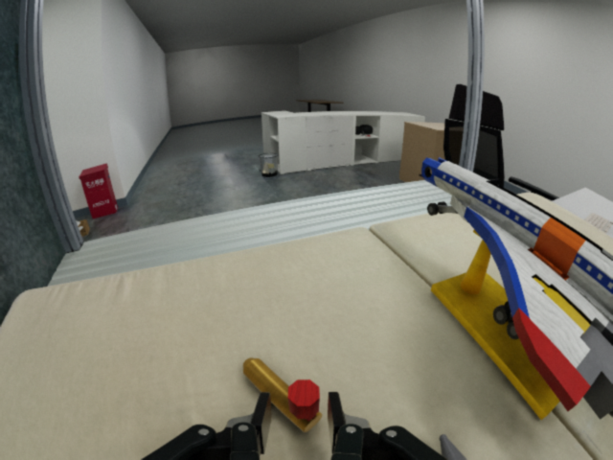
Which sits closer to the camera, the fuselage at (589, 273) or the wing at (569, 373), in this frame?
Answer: The wing is in front.
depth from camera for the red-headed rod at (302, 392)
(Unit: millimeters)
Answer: The depth is 153 millimeters.
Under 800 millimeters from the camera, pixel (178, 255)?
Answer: Yes.
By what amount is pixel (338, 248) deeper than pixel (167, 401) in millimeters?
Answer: Close to 207 millimeters.
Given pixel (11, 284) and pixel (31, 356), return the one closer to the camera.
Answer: Pixel (31, 356), I think.
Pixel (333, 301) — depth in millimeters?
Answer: That's 298 millimeters.
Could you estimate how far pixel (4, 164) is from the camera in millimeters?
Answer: Maybe 259 millimeters.
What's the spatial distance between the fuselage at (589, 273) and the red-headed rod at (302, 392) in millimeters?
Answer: Close to 230 millimeters.
